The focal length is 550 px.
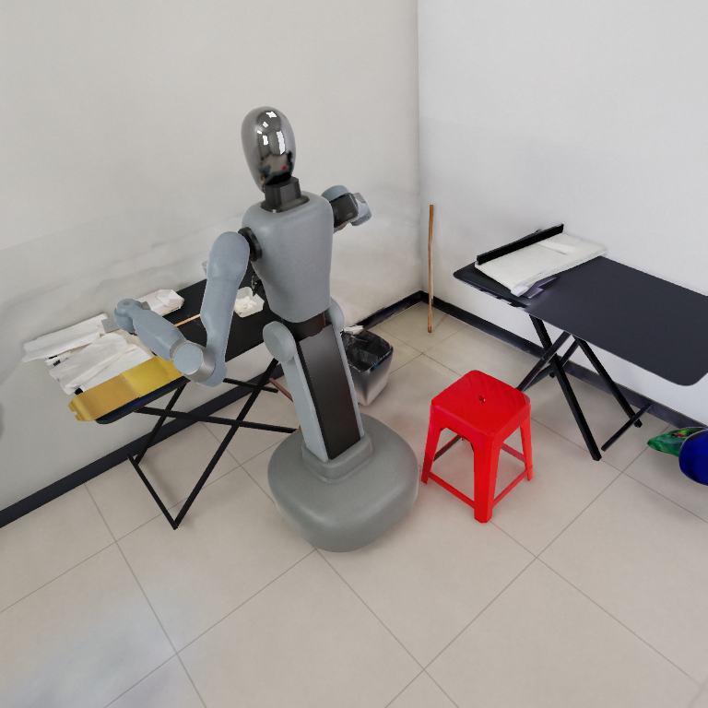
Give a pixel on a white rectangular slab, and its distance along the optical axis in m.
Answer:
(523,274), 2.259 m

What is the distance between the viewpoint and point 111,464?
8.489ft

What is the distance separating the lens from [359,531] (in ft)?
6.58

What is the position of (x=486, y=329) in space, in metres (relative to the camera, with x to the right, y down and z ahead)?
(0.775, -0.143, 3.198)

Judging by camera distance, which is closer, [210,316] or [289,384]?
[210,316]

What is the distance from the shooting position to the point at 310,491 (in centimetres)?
206.3

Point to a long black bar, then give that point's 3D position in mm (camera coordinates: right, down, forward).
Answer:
[531, 240], at (793, -509, 2440)

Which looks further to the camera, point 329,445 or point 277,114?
point 329,445

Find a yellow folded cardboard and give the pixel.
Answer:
(95, 404)

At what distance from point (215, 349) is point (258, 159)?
0.54 meters

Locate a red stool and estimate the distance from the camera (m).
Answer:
[484, 430], 1.972 m

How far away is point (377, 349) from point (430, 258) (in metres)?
0.67

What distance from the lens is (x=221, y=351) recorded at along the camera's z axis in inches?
57.97

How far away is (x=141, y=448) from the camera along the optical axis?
8.460ft

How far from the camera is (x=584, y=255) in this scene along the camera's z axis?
2.34m

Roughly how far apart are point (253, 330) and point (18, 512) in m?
1.37

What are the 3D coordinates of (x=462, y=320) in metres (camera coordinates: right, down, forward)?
(0.660, -0.205, 3.325)

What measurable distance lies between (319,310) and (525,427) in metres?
0.95

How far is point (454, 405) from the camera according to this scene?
6.867ft

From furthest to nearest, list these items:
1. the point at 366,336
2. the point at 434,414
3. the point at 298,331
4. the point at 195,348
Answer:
1. the point at 366,336
2. the point at 434,414
3. the point at 298,331
4. the point at 195,348

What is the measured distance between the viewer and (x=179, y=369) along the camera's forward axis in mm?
1427
